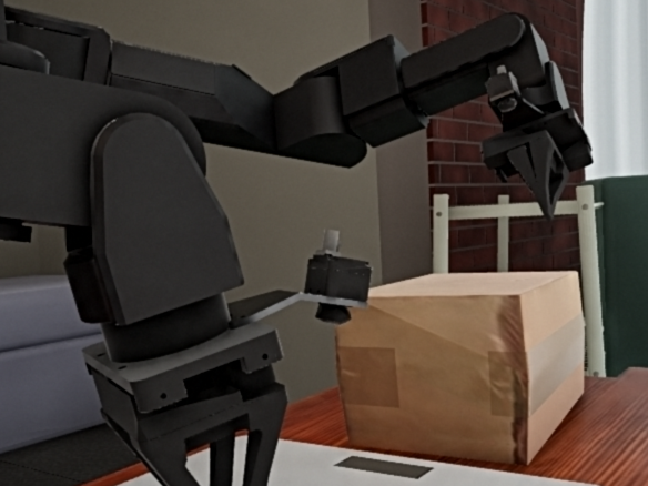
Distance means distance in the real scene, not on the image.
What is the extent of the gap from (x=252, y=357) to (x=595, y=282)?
1.329 metres

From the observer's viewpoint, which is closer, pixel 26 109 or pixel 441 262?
pixel 26 109

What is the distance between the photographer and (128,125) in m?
0.314

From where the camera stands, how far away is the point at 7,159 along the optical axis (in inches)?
11.89

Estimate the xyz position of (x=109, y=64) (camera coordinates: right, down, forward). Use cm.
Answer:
(-23.9, -19.8, 88.8)

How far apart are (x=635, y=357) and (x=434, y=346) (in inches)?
70.15

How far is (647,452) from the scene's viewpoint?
0.553 metres

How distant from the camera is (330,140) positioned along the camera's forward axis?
995 millimetres

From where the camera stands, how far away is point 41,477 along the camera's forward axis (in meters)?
2.147

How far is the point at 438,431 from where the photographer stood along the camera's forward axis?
56.3cm

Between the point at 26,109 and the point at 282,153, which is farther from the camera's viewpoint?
the point at 282,153

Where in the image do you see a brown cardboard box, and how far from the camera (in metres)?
(468, 322), 0.546 metres

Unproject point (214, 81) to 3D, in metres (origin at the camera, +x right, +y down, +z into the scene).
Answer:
(-0.127, -0.188, 0.931)

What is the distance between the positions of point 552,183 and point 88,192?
621 millimetres

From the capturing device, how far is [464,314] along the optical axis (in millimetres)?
547

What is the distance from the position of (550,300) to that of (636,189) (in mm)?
1674

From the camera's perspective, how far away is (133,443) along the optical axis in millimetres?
329
